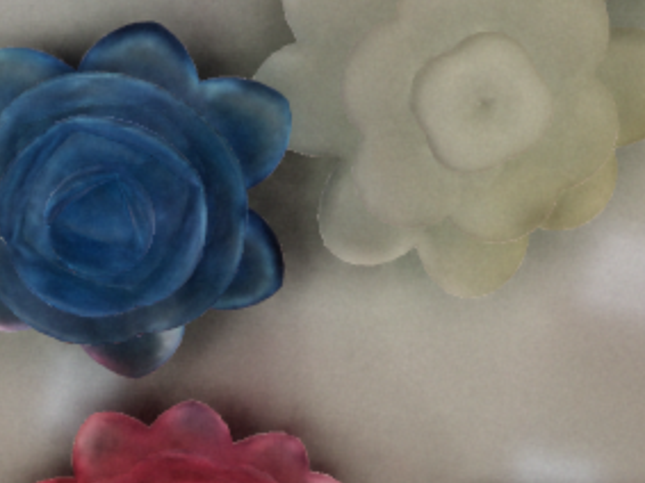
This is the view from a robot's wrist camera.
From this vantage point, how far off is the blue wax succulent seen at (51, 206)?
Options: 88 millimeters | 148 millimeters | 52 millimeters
88 millimeters
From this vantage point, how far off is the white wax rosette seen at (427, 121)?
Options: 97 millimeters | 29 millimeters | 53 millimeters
97 millimeters
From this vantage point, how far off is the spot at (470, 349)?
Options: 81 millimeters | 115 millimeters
115 millimeters
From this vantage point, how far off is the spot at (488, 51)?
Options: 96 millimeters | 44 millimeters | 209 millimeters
96 millimeters
